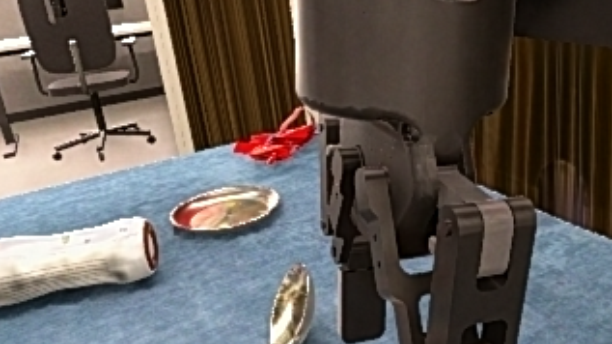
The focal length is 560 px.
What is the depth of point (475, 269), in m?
0.150
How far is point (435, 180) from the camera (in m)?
0.168
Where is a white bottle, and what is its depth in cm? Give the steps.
Location: (26, 269)
Edges: (45, 235), (55, 289)
Size in pixels = sqrt((55 - 45)^2 + (289 - 235)^2) = 55 px
Physical size: about 5.4 cm
Distance = focal length * physical size / size in pixels = 560 * 5.4 / 55 = 55.0 cm
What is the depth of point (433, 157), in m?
0.170
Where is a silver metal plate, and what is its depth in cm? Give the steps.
Location: (219, 213)
Edges: (172, 221), (279, 199)
Size in pixels = sqrt((279 - 172)^2 + (221 - 199)^2) = 109 px
Physical size: about 13.5 cm
Distance = focal length * physical size / size in pixels = 560 * 13.5 / 109 = 69.4 cm
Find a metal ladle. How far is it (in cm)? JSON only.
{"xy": [284, 325], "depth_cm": 46.6}
